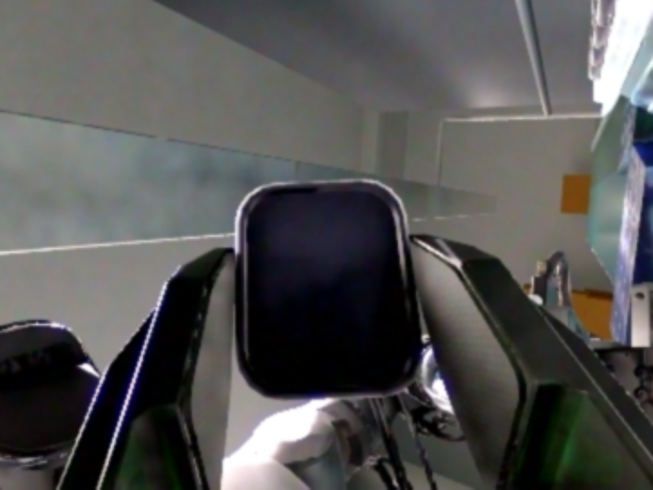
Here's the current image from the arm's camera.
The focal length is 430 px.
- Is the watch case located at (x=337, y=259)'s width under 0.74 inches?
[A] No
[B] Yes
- A
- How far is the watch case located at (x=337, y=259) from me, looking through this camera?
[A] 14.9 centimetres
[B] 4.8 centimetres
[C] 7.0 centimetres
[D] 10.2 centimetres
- D
